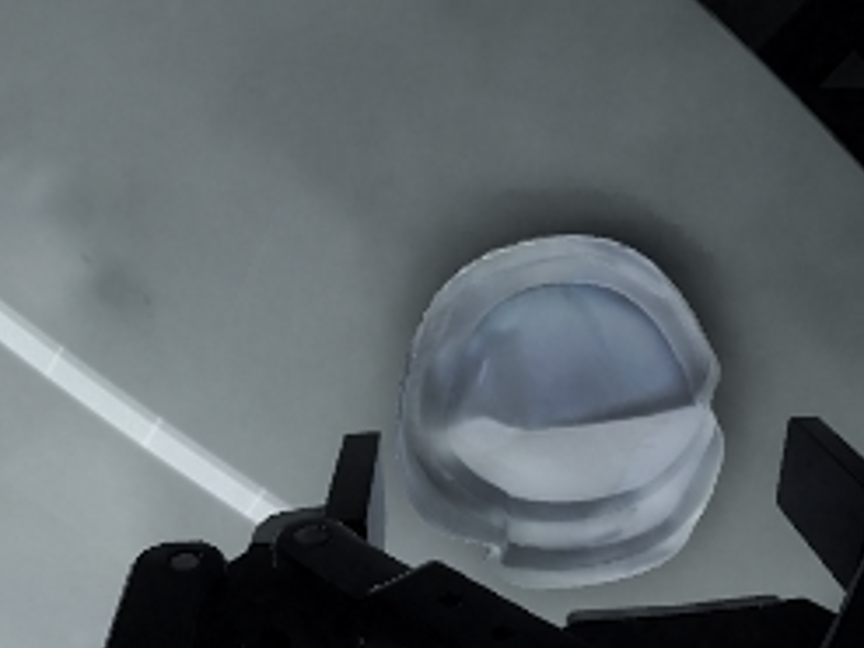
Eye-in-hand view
teleop here, will the crumpled white cup at column 575, row 460 fit between the pads at 0.046 metres open? (Y/N)
Answer: N
What depth does the camera see the crumpled white cup at column 575, row 460 at?
Answer: 0.194 metres
